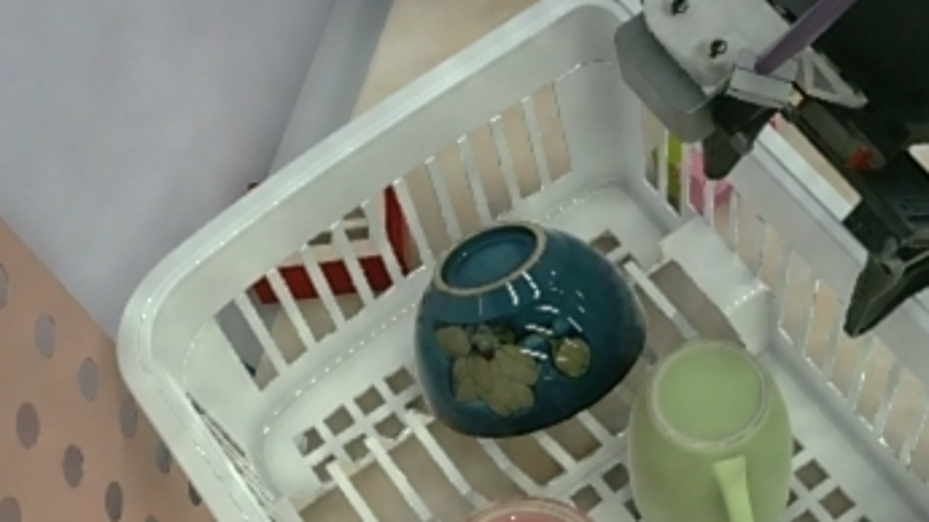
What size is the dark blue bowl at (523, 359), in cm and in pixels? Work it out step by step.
Actual span ≈ 11.7 cm
Opposite edges: (417, 377), (622, 274)
Span in the image = √((622 − 417)² + (377 − 274)²) = 229 px
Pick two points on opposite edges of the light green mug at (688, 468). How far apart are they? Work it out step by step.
Actual span ≈ 7.8 cm
Opposite edges: (628, 468), (790, 468)
Span in the image = 790 − 628 = 162 px
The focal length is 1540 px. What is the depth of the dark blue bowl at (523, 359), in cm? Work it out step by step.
Distance from the camera = focal length × actual span / span in the image = 1540 × 11.7 / 229 = 78.7 cm
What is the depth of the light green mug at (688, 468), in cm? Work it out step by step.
Distance from the camera = focal length × actual span / span in the image = 1540 × 7.8 / 162 = 74.1 cm
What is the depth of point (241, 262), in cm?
76.1
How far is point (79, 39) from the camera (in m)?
0.72
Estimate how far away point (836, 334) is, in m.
0.76
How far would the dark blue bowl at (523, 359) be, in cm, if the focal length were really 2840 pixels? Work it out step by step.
Distance from the camera = focal length × actual span / span in the image = 2840 × 11.7 / 229 = 145.1 cm
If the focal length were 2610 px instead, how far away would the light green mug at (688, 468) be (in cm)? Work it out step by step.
Distance from the camera = focal length × actual span / span in the image = 2610 × 7.8 / 162 = 125.7 cm
